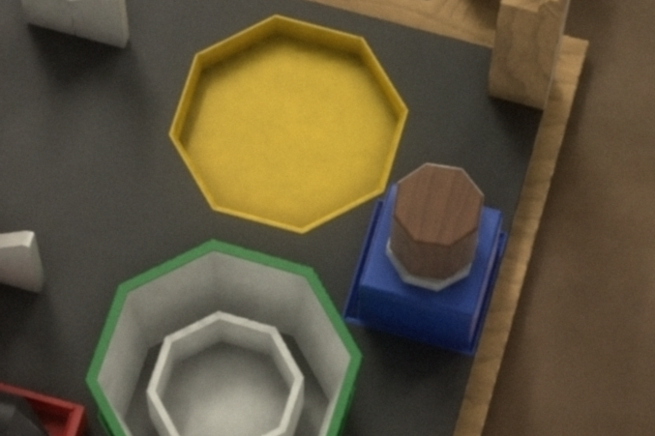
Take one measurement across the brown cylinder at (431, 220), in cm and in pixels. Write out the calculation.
True span ≈ 2.0 cm
Opposite edges: (392, 215), (478, 228)
Apparent span = √((478 - 392)² + (228 - 215)²) = 87 px
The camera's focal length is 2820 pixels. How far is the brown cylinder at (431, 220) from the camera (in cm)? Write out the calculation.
Depth = focal length × true span / apparent span = 2820 × 2.0 / 87 = 64.8 cm
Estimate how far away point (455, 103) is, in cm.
70.2
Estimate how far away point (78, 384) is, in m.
0.672
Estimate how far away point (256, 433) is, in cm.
67.0
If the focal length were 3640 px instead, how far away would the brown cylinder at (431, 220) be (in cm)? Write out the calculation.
Depth = focal length × true span / apparent span = 3640 × 2.0 / 87 = 83.7 cm
